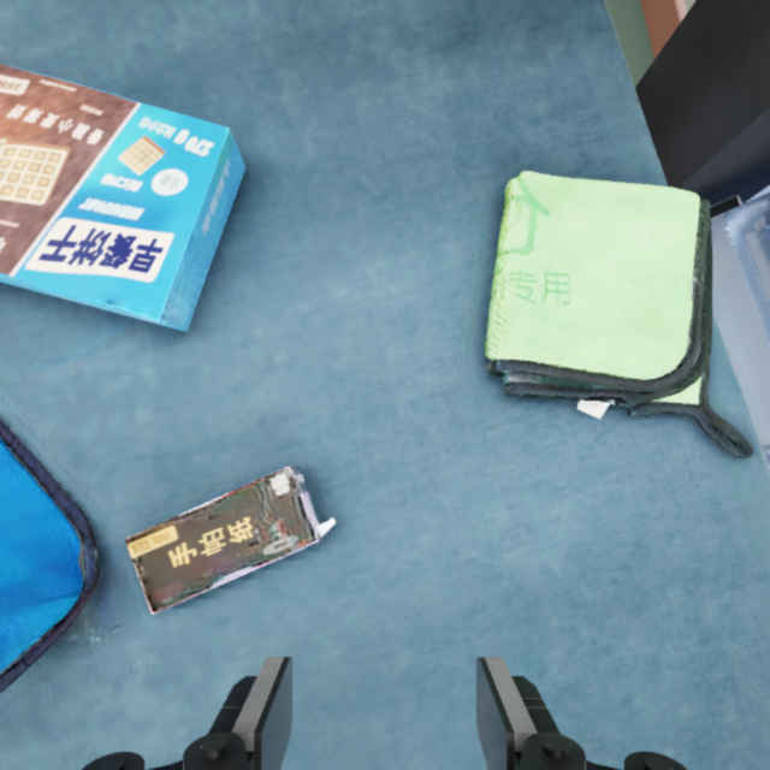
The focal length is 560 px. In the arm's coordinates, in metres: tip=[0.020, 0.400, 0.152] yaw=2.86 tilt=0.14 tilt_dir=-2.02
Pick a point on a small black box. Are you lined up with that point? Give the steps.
Small black box: pixel (217, 548)
Where the gripper would land: (376, 559)
Error right in the picture ~ -0.097 m
Error up in the picture ~ 0.012 m
Picture right, in the arm's axes = (cos(yaw), sin(yaw)) = (cos(2.86), sin(2.86)) = (-0.961, 0.278)
Picture up, in the arm's axes = (-sin(yaw), cos(yaw)) = (-0.278, -0.961)
Move = error right * picture right + error up * picture up = -0.097 * (-0.961, 0.278) + 0.012 * (-0.278, -0.961) = (0.090, -0.038) m
Goal = tip + move = (0.020, 0.400) + (0.090, -0.038) = (0.110, 0.362) m
Length of the move = sqrt(0.090**2 + (-0.038)**2) = 0.098 m
Lined up (within 0.02 m)? 0.098 >= 0.02, so no
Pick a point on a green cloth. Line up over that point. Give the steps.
Green cloth: pixel (586, 272)
Where the gripper would land: (376, 559)
Error right in the picture ~ 0.140 m
Error up in the picture ~ 0.192 m
Picture right, in the arm's axes = (cos(yaw), sin(yaw)) = (cos(2.86), sin(2.86)) = (-0.961, 0.278)
Picture up, in the arm's axes = (-sin(yaw), cos(yaw)) = (-0.278, -0.961)
Move = error right * picture right + error up * picture up = 0.140 * (-0.961, 0.278) + 0.192 * (-0.278, -0.961) = (-0.188, -0.146) m
Goal = tip + move = (0.020, 0.400) + (-0.188, -0.146) = (-0.168, 0.254) m
Length of the move = sqrt((-0.188)**2 + (-0.146)**2) = 0.238 m
Already lined up (within 0.02 m)? 0.238 >= 0.02, so no
